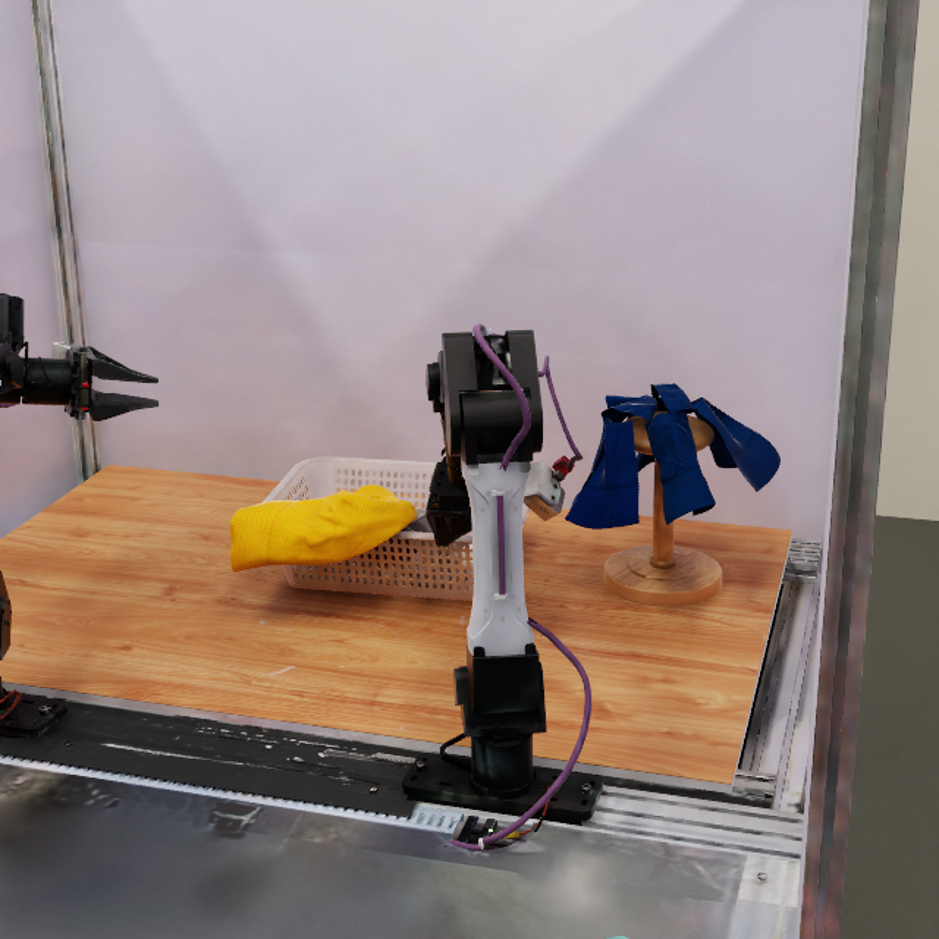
1. Could you tell me how far apart the yellow hat seen at (x=346, y=517) and the blue hat seen at (x=615, y=467) really are? Report lengths in feet. Leave out the unit.
1.1
2. Whats the length of the yellow hat seen at (x=346, y=517)
Report lengths in feet. Leave out the unit.
0.8
3. What's the z-distance of the wooden hat stand seen at (x=649, y=565) from the camera? Report lengths in feet. Leave out the unit.
6.7
4. Depth estimate for the yellow hat seen at (x=346, y=517), please. Report lengths in feet. Leave out the unit.
6.3
